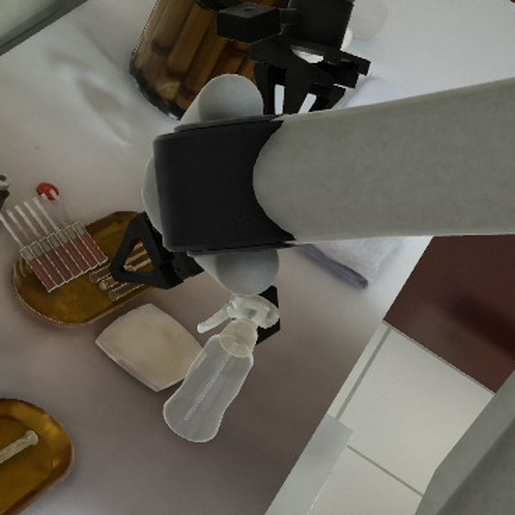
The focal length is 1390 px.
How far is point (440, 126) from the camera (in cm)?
66.0
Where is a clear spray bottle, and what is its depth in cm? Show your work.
Position in the image: (196, 399)
Edges: (191, 364), (239, 390)
Apparent size = √((239 − 191)² + (390 − 364)²) = 55 px
Actual size ≈ 4.3 cm
Depth = focal length × actual size ÷ apparent size = 1390 × 4.3 ÷ 55 = 108.7 cm
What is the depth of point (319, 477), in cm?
178.4
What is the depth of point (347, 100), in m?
1.654
